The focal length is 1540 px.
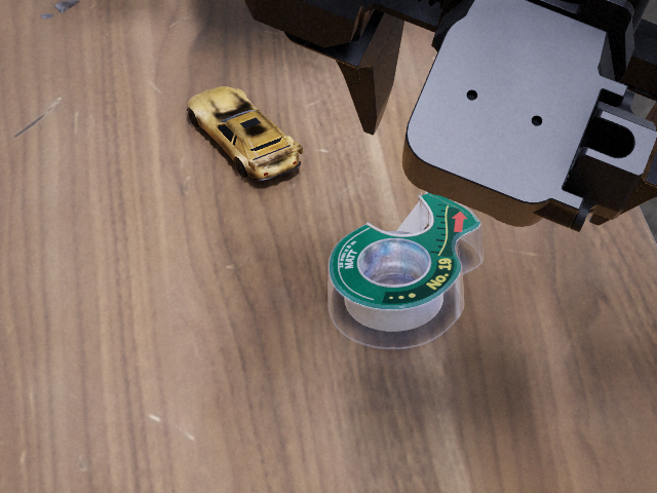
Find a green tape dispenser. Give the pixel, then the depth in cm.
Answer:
(381,300), 62.5 cm

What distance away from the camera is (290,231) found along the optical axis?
698 mm

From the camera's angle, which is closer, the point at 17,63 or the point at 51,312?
the point at 51,312

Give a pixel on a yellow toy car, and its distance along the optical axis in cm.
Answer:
(264, 150), 72.4 cm

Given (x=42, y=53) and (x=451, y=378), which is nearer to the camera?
(x=451, y=378)

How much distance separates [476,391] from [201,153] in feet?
0.678

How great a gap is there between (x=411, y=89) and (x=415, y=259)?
149mm

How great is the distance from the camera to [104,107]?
78.2cm

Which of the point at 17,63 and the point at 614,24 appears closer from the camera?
the point at 614,24

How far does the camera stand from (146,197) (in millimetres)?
722

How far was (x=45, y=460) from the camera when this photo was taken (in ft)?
1.961

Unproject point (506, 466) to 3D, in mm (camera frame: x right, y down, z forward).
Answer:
(68, 83, 584)

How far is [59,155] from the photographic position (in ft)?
2.466

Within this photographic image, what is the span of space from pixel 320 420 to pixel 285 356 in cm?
4.0

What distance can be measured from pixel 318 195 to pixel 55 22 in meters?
0.219

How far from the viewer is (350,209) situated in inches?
27.89

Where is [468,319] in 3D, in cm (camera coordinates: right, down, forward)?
(5.9, 3.1, 64.7)

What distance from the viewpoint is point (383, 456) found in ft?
1.938

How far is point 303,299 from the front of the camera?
662 millimetres
